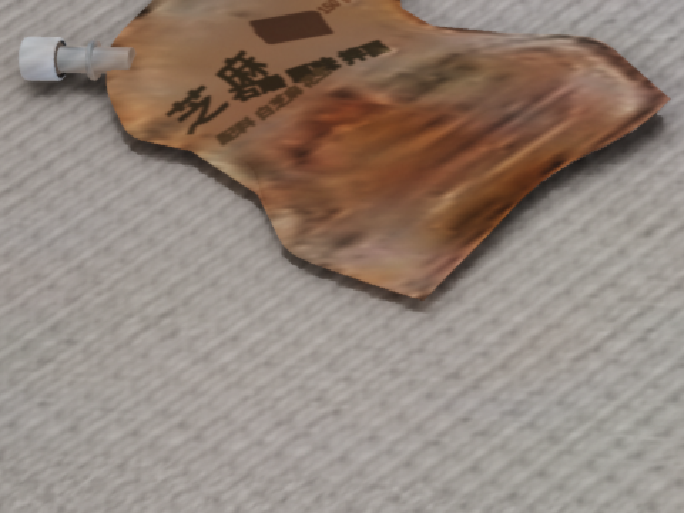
Guess how far the brown spout pouch at pixel (x=423, y=137) is from the lens.

947 millimetres.

Tell me if pixel (x=120, y=0) is farther away than pixel (x=224, y=456).

Yep.

Give the depth of pixel (x=660, y=248) relative to the camera.

904 millimetres.

If I'm looking through this camera, how far away is pixel (x=527, y=452)?

850 millimetres.

